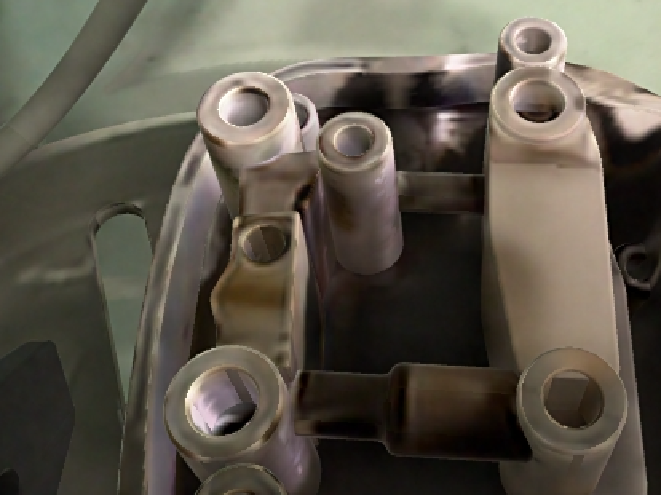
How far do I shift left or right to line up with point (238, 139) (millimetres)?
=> Relative to the jaws, the side-to-side position of point (238, 139) is 29 millimetres left.
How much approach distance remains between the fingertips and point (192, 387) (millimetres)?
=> Counting only the direction the gripper points, point (192, 387) is ahead of the jaw tips by 5 millimetres.
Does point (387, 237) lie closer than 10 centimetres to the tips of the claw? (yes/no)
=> yes
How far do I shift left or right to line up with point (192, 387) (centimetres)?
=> Compared with the fingertips, point (192, 387) sits off to the side by 2.9 centimetres left.
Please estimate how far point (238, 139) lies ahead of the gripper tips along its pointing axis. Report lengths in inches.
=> The fingertips would draw level with point (238, 139) after a forward move of 1.7 inches.
